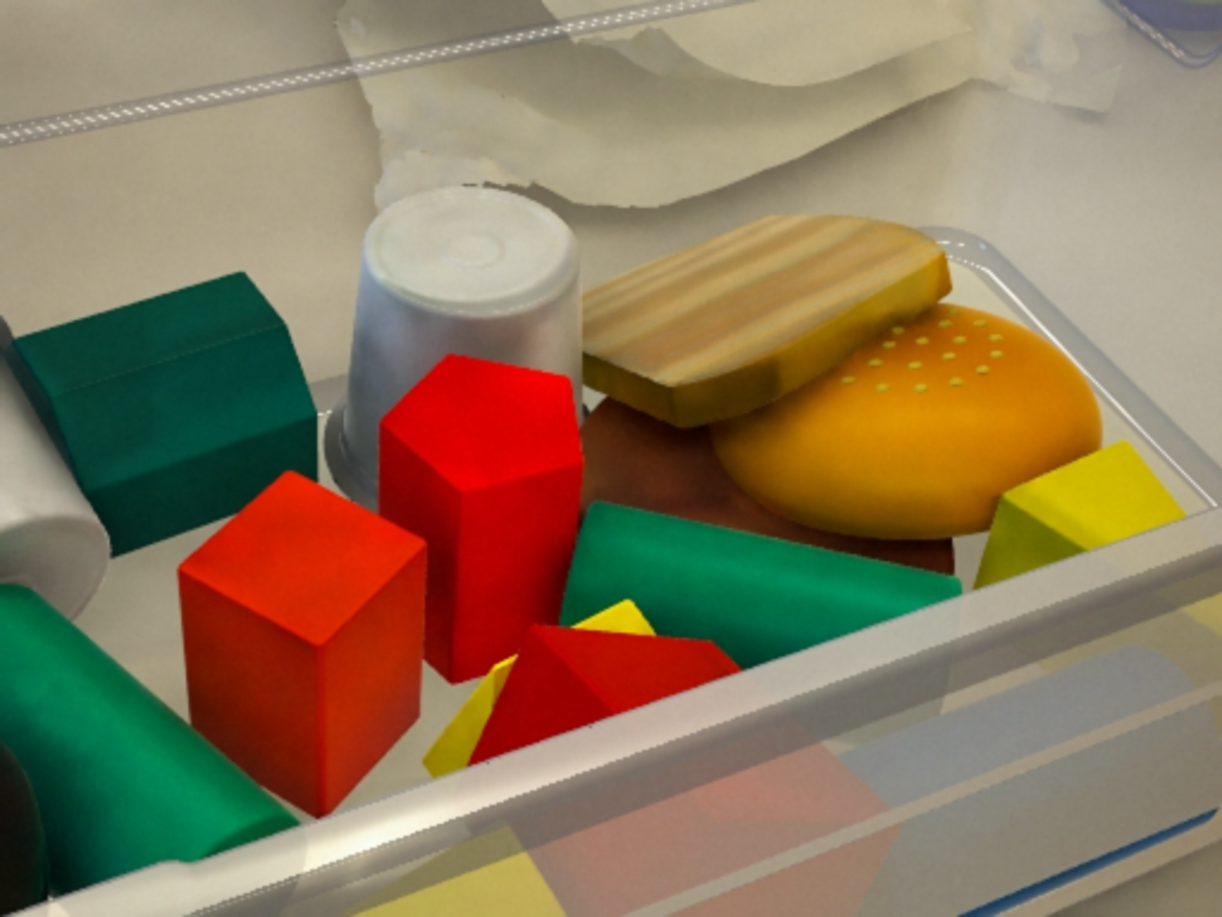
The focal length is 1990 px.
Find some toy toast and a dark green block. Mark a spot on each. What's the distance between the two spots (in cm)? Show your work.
Toy toast: at (788, 294), depth: about 35.9 cm
Dark green block: at (189, 395), depth: about 31.7 cm
Offset in the image plane: about 10.1 cm
Depth offset = 35.9 - 31.7 = 4.2 cm
Straight-line distance = sqrt(offset in the image plane^2 + depth offset^2) = sqrt(10.1^2 + 4.2^2) = 10.9 cm
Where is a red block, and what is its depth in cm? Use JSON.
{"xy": [280, 600], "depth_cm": 27.8}
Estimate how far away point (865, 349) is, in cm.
35.0
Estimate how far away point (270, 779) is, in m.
0.300
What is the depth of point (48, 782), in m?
0.269
